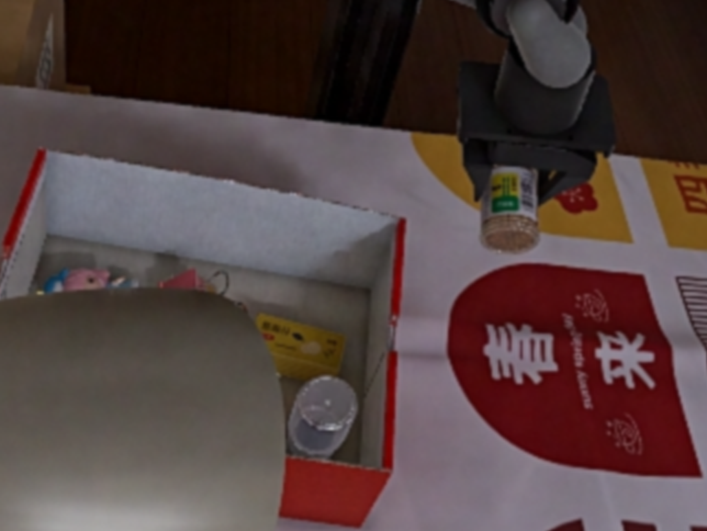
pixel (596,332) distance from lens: 31.8 inches.
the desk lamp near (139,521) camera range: 10.7 inches.
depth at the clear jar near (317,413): 25.0 inches.
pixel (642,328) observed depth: 32.7 inches.
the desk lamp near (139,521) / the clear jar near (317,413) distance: 14.4 inches.
